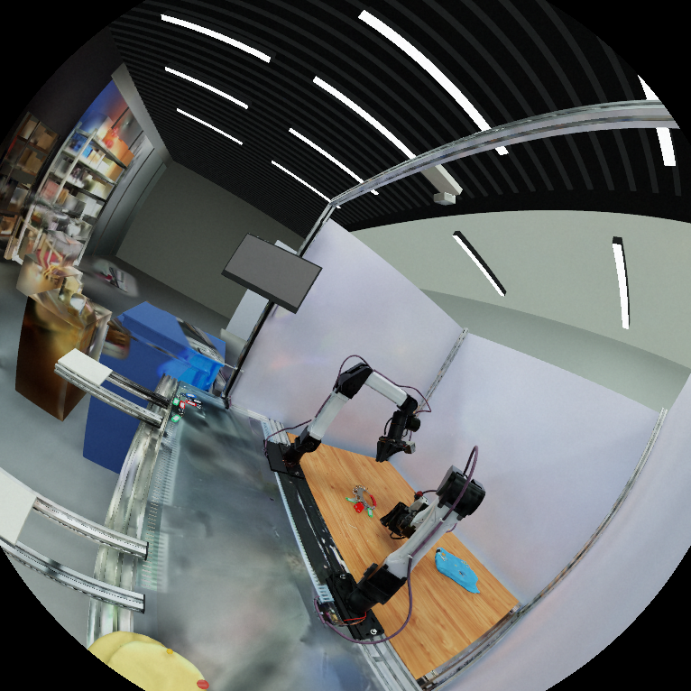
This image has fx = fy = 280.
Q: How far is pixel (x=468, y=565) from where the picture was taken?
A: 0.784 meters
Q: Need depth of pixel (x=139, y=411) from the camera.
A: 0.640 meters
Q: So is pixel (x=290, y=546) further from the camera than 0.9 meters, would you say? Answer yes or no.
A: no
Q: Distance to pixel (x=240, y=493) exceeds distance to pixel (x=524, y=130) by how much?
A: 0.383 meters
